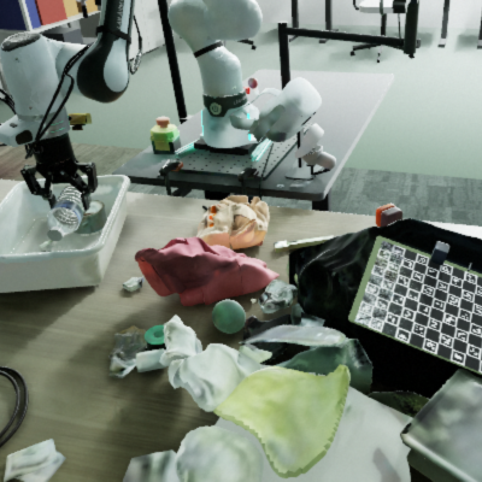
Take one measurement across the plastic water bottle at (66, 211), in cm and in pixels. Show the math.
Physical span ≈ 6.1 cm
Opposite edges: (54, 204), (81, 220)
Span in the image = sqrt((81 - 54)^2 + (220 - 204)^2) = 31 px
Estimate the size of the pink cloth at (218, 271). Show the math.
Physical span ≈ 25.5 cm
Opposite edges: (141, 271), (273, 271)
Span in the image = 273 - 141 = 132 px
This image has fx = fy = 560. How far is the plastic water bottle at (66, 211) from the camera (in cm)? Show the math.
Depth = focal length * physical span / span in the image = 560 * 6.1 / 31 = 110.2 cm
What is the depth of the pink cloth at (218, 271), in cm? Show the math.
Depth = focal length * physical span / span in the image = 560 * 25.5 / 132 = 108.2 cm
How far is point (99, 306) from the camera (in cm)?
107.0
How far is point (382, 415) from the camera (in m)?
0.742
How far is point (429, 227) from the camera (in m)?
0.961
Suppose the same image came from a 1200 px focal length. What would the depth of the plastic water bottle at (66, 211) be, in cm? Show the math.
Depth = focal length * physical span / span in the image = 1200 * 6.1 / 31 = 236.1 cm
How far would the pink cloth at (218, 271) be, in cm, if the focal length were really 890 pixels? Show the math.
Depth = focal length * physical span / span in the image = 890 * 25.5 / 132 = 171.9 cm
